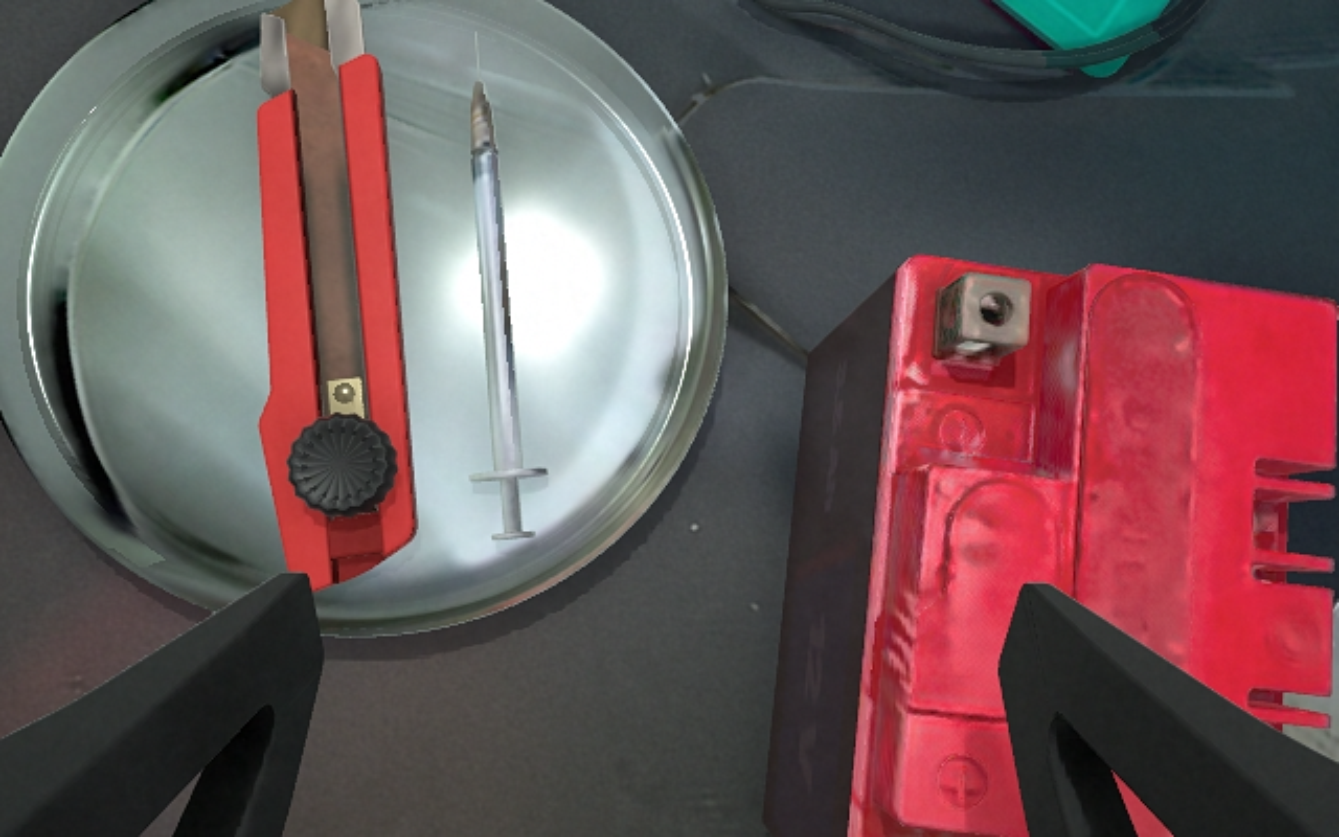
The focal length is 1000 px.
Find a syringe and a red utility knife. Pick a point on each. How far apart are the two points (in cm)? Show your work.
Syringe: pixel (498, 394), depth ≈ 22.1 cm
Red utility knife: pixel (316, 293), depth ≈ 22.2 cm
Offset in the image plane ≈ 4.6 cm
Depth offset = 22.2 - 22.1 = 0.1 cm
Total distance = sqrt(offset in the image plane^2 + depth offset^2) = sqrt(4.6^2 + 0.1^2) = 4.6 cm
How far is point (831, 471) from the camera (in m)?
0.199
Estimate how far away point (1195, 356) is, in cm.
15.6
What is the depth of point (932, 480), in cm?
15.0
